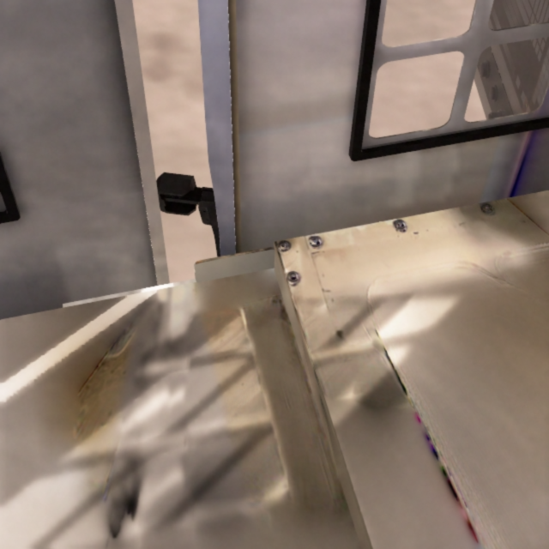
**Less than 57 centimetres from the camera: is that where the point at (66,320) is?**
no

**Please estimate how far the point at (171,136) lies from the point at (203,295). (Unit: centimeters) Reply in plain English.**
I'd say 193 centimetres.

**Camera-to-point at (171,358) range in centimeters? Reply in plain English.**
81 centimetres or so.

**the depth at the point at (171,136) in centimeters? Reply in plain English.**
Approximately 272 centimetres.

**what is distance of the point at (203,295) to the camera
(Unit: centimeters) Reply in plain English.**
85 centimetres, roughly.

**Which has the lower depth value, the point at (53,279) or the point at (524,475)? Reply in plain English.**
It looks like the point at (524,475) is nearer.

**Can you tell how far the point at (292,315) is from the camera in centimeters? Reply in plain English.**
81 centimetres or so.

